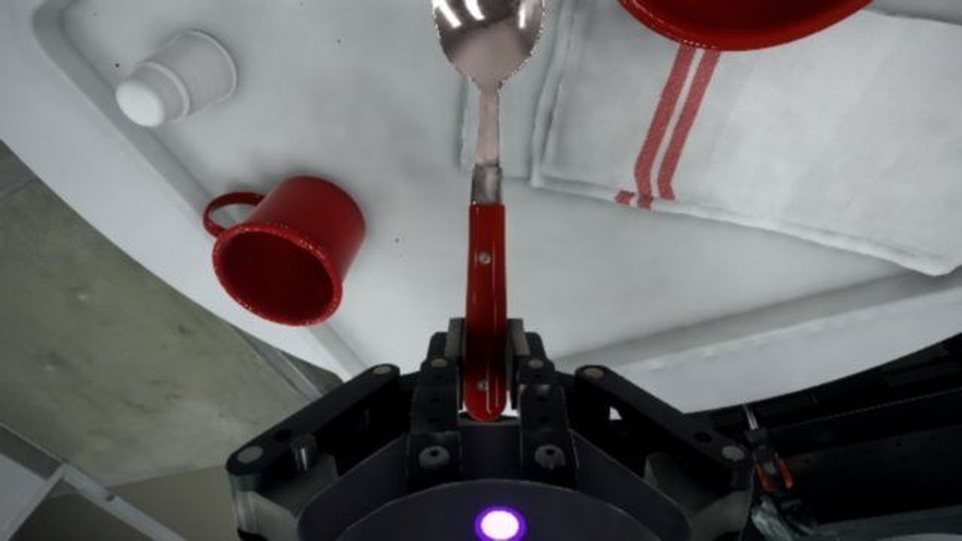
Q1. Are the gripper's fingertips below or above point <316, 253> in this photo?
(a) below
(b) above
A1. a

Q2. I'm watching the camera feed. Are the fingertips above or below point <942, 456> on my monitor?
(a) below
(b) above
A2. b

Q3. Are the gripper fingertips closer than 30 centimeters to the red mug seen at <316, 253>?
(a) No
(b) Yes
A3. b

